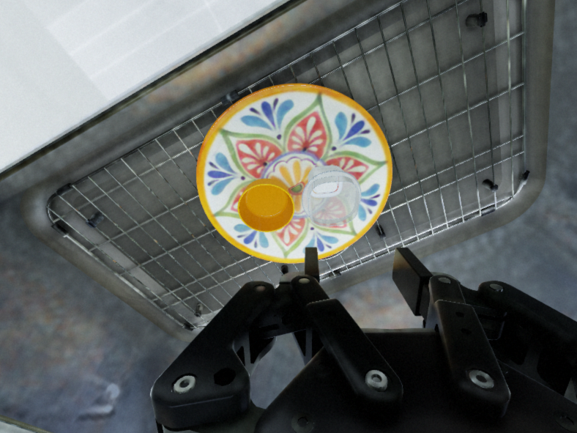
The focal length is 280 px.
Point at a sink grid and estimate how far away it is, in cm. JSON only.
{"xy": [471, 23], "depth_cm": 31.7}
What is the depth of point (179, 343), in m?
0.53
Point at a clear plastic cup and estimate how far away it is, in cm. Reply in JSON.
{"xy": [324, 179], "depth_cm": 32.2}
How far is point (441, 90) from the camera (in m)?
0.34
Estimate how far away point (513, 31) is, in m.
0.33
